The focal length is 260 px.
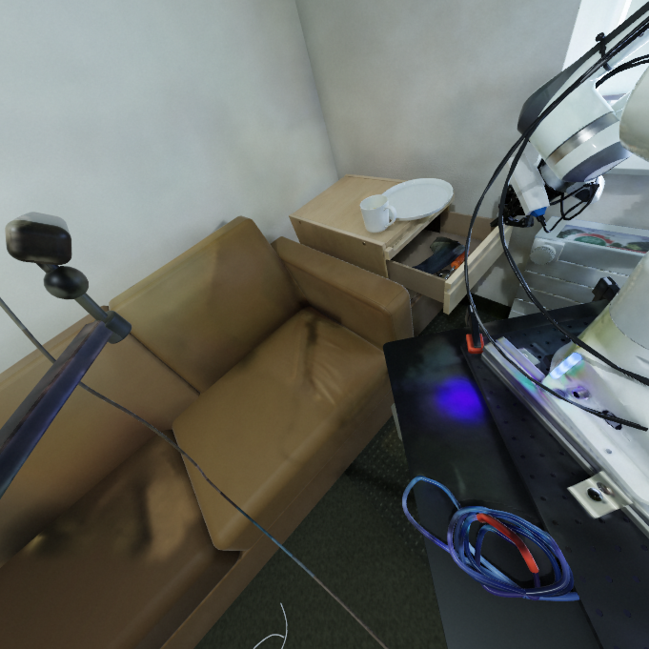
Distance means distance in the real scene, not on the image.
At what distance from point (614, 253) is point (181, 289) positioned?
1329 millimetres

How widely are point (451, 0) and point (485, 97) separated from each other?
0.263 meters

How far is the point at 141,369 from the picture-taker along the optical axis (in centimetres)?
90.4

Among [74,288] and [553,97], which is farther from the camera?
[553,97]

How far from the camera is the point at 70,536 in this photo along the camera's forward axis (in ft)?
2.738

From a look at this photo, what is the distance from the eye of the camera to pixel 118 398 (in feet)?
2.922

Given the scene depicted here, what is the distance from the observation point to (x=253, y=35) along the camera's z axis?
926mm

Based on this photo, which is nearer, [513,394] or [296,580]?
[513,394]

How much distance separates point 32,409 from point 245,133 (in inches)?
48.51

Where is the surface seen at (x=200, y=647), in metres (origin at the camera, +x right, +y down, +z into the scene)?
(-0.434, 1.114, 0.969)

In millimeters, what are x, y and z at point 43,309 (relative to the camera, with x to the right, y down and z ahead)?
(-1005, -64, 913)

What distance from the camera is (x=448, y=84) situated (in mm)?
810

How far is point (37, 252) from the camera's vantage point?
0.610ft

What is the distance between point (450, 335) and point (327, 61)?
1257mm

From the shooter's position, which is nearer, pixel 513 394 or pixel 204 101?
pixel 513 394

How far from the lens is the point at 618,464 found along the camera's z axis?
12.84 inches

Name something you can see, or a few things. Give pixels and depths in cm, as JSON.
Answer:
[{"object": "white mug", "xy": [376, 219], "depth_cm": 83.6}, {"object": "white plate", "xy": [422, 192], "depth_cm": 94.8}]

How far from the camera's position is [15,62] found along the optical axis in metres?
0.639
